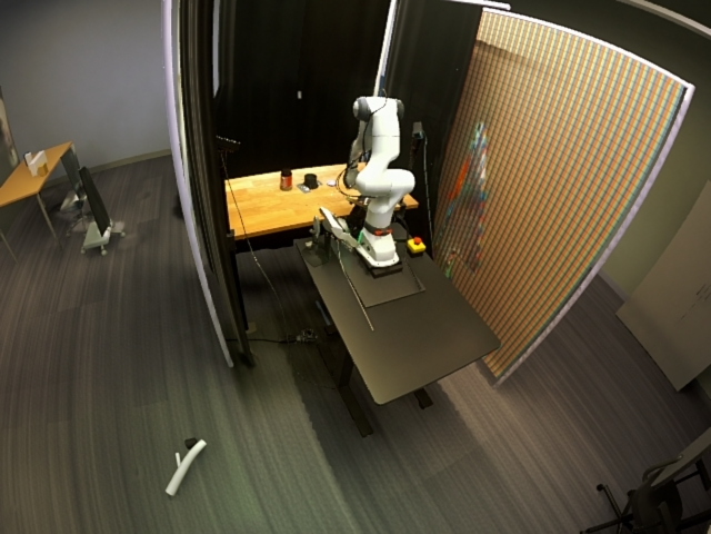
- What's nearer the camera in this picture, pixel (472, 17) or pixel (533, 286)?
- Looks like pixel (472, 17).
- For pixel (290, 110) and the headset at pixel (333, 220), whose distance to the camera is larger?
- It's pixel (290, 110).
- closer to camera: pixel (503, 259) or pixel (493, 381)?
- Pixel (503, 259), it seems.
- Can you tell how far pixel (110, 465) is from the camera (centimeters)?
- 122 centimeters.
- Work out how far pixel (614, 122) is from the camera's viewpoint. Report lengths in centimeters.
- It's roughly 91 centimeters from the lens.
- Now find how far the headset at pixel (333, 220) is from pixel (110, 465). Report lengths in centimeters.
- The distance is about 190 centimeters.
